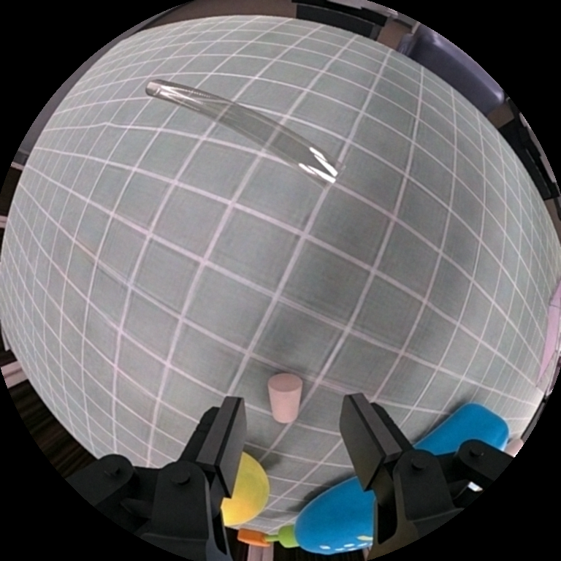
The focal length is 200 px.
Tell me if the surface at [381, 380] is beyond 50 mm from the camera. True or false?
True.
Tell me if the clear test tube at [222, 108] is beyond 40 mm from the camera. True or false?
True.
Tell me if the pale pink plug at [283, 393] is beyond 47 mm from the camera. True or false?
True.
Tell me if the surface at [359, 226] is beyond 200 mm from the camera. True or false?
False.
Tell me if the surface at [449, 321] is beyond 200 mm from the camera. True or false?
False.
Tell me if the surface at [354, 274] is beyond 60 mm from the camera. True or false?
True.
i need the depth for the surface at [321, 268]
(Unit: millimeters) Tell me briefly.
It's about 113 mm away.
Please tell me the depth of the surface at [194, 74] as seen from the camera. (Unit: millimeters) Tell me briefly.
Roughly 107 mm.
